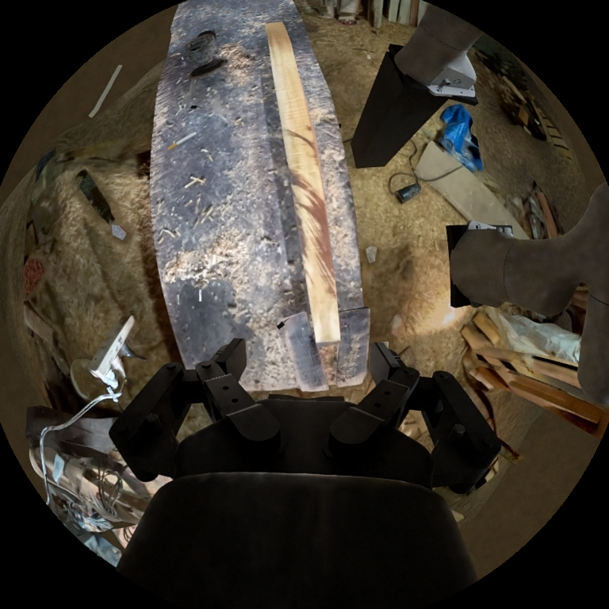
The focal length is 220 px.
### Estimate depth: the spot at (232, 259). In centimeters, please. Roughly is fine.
Approximately 40 centimeters

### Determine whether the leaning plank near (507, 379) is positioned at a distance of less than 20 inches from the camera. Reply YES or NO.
NO

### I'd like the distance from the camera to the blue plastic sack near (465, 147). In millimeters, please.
Approximately 735 millimeters

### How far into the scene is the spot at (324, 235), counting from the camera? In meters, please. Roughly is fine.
Approximately 0.32 meters

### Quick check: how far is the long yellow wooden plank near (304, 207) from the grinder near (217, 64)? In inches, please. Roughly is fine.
Approximately 18 inches

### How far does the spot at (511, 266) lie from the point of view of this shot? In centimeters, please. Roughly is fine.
Approximately 23 centimeters

